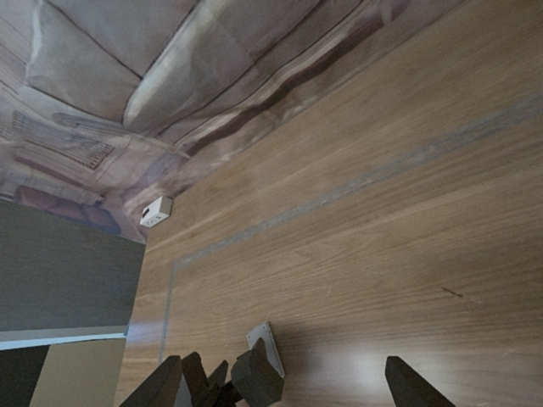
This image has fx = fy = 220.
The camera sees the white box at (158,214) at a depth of 79 centimetres.
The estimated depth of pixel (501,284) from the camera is 25 centimetres.
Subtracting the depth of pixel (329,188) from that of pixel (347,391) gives -13 centimetres.
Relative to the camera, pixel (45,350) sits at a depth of 129 centimetres.
